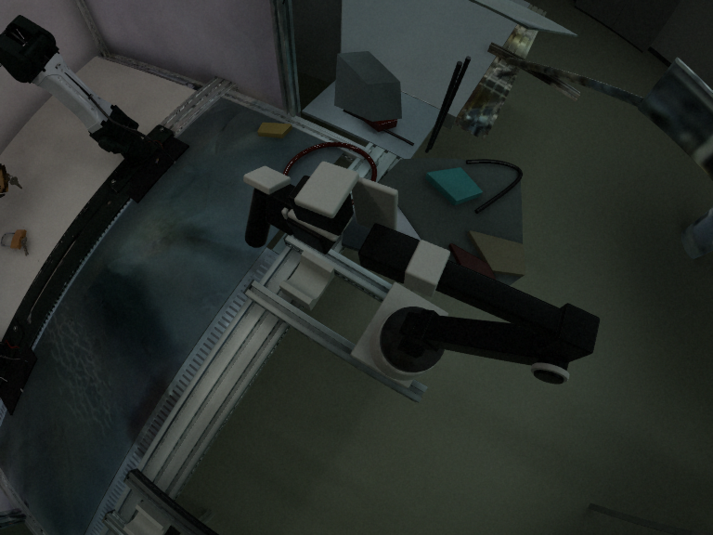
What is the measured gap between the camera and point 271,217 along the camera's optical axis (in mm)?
278

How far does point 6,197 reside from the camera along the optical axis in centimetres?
62.5

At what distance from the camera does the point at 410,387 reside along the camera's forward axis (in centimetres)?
51.4

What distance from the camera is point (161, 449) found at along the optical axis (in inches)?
18.28

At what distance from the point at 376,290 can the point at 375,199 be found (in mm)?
338

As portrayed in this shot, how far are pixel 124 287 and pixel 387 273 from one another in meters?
0.58

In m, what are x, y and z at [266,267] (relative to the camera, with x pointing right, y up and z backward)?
(-0.163, 0.001, -0.597)

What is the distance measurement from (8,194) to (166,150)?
643 millimetres

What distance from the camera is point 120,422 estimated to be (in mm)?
471

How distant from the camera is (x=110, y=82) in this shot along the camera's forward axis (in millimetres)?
791

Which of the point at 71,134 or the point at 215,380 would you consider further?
the point at 71,134

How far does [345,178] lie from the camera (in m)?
0.22

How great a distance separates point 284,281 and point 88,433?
512mm

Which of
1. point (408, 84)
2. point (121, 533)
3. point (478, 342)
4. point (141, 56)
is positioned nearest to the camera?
point (478, 342)

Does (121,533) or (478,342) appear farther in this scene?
(121,533)

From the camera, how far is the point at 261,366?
0.54 meters

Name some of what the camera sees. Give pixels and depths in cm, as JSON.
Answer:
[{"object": "tan flat block", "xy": [501, 253], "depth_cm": 61.6}, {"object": "yellow block", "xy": [267, 130], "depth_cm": 69.0}, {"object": "teal block", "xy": [453, 190], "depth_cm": 65.2}, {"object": "black curved rod", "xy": [513, 166], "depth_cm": 70.6}]

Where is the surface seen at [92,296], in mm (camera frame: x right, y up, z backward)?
(-551, -61, -549)
